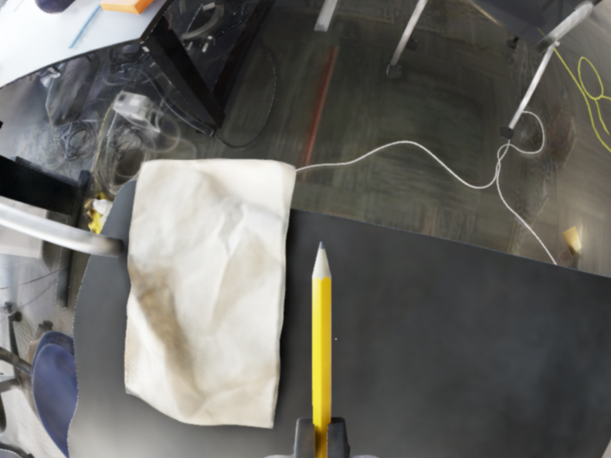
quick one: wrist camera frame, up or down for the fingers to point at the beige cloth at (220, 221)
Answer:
up
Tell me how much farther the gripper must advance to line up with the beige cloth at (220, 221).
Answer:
around 1.8 inches
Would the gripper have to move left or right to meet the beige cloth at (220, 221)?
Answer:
left
